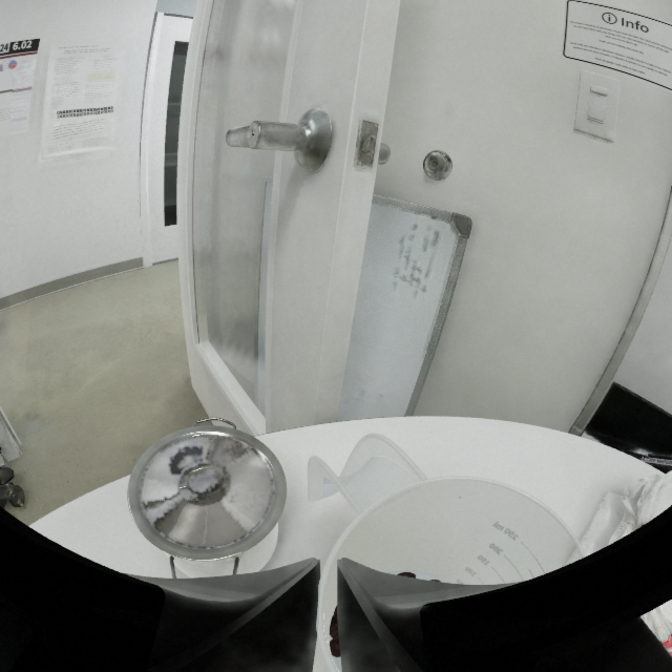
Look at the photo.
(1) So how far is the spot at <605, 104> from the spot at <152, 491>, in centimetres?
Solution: 72.3 centimetres
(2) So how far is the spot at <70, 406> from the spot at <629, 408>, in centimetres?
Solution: 183.7 centimetres
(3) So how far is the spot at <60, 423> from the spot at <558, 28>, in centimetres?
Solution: 191.6 centimetres
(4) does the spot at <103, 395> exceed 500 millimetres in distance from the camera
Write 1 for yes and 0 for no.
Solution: 1
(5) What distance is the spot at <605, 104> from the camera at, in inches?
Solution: 12.4 inches
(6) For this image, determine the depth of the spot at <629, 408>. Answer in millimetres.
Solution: 428 millimetres
